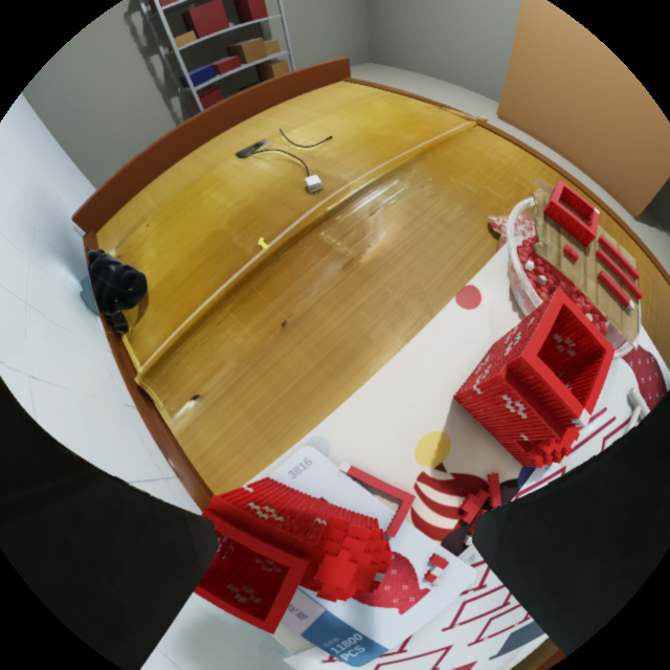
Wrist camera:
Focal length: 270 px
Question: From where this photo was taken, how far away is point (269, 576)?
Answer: approximately 5 inches

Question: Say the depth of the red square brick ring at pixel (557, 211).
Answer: approximately 7 inches

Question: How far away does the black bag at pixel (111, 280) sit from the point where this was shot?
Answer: approximately 25 inches

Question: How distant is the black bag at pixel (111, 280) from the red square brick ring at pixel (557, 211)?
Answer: approximately 39 inches

